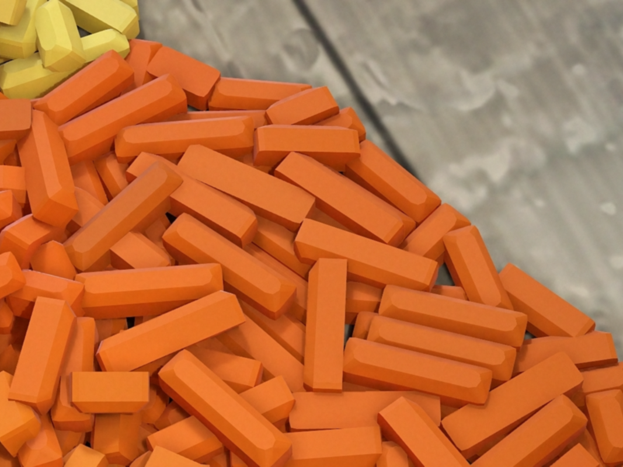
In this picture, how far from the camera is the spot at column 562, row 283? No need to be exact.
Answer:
around 15 inches
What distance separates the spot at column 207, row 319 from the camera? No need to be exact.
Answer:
around 14 inches
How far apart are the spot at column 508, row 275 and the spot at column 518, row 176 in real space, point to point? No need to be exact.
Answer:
around 1 inch
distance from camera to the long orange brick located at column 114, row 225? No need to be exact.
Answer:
around 15 inches
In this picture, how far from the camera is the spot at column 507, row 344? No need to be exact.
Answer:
around 15 inches
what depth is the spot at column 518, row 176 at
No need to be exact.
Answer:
around 16 inches
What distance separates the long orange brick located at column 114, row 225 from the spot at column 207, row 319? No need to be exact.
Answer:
around 1 inch
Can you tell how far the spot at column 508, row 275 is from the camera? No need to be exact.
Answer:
around 15 inches
